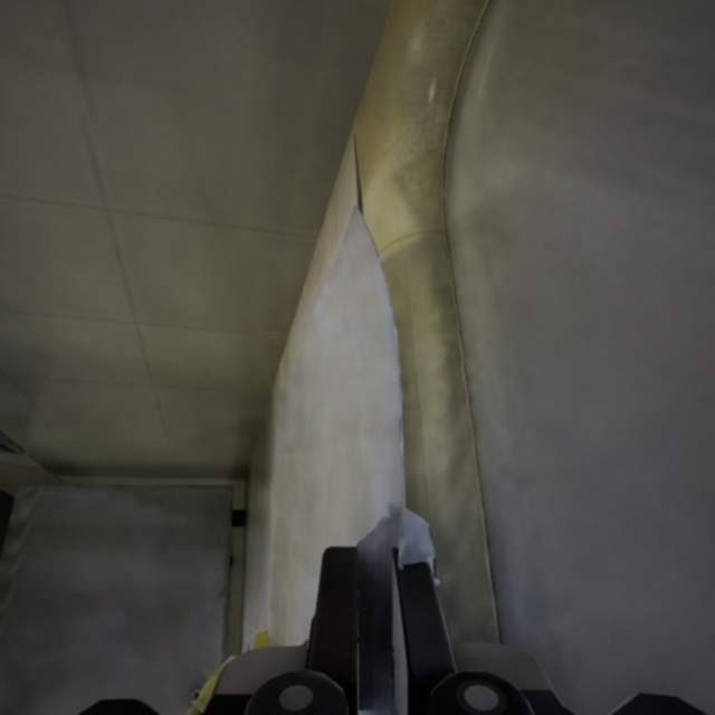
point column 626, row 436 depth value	5 in
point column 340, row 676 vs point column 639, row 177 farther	point column 639, row 177
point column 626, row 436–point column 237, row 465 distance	25 in
